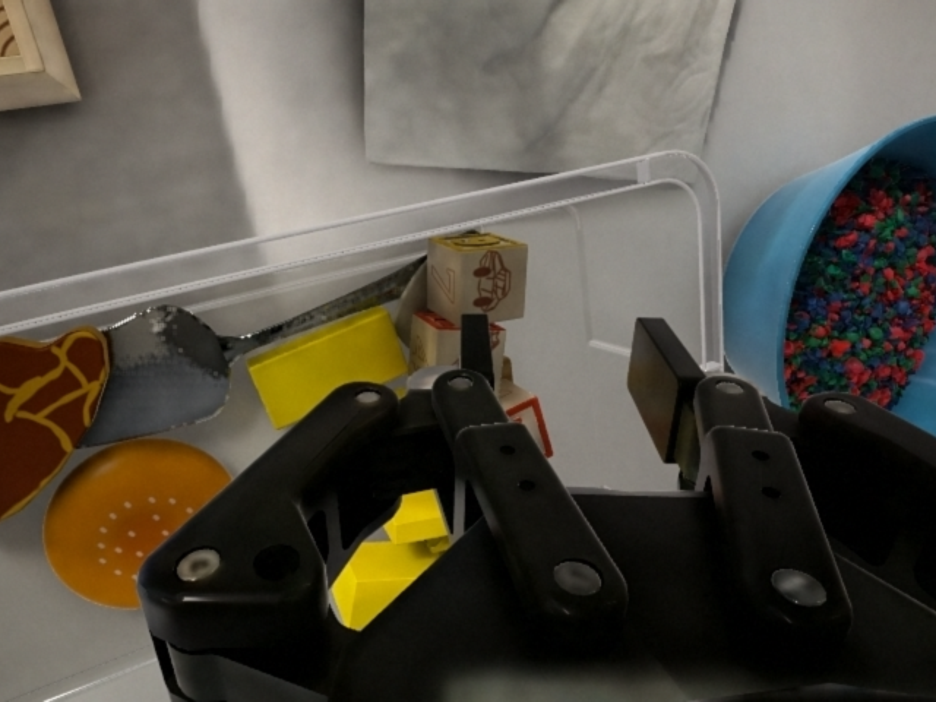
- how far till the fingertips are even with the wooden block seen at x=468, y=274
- 6.7cm
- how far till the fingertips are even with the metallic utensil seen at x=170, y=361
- 4.8cm
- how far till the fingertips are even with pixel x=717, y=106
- 17.9cm
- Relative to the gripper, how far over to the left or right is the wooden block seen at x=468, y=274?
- left: 2.3cm
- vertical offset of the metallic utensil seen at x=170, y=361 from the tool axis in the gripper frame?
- down: 3.0cm
